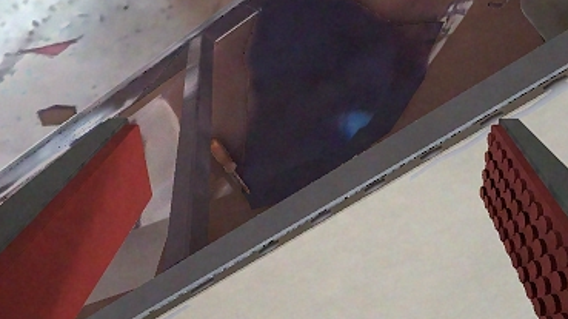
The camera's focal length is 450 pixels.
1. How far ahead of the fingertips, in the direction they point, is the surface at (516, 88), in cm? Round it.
16 centimeters
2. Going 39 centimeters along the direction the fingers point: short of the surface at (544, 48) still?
Nope
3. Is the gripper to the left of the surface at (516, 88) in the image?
Yep
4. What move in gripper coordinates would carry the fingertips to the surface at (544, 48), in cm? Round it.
Right by 14 centimeters; down by 3 centimeters; forward by 18 centimeters
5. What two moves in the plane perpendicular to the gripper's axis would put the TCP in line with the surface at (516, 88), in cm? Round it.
Right by 12 centimeters; down by 5 centimeters
